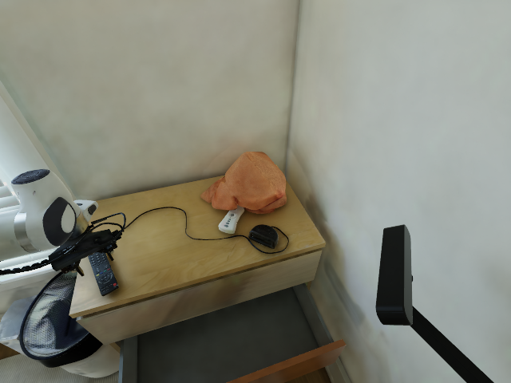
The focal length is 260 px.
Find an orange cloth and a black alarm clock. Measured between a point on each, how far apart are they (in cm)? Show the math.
Orange cloth: at (248, 183), depth ≈ 93.7 cm
Black alarm clock: at (271, 241), depth ≈ 88.2 cm
Gap across the image ≈ 20.9 cm
Depth gap = 93.7 − 88.2 = 5.5 cm
Total distance = √(gap across the image² + depth gap²) = √(20.9² + 5.5²) = 21.6 cm
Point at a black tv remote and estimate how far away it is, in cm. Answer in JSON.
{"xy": [106, 278], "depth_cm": 79.3}
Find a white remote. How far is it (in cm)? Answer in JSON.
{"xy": [228, 222], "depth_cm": 94.4}
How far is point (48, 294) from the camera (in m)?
1.155
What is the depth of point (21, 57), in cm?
73.6
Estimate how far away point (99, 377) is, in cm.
125.5
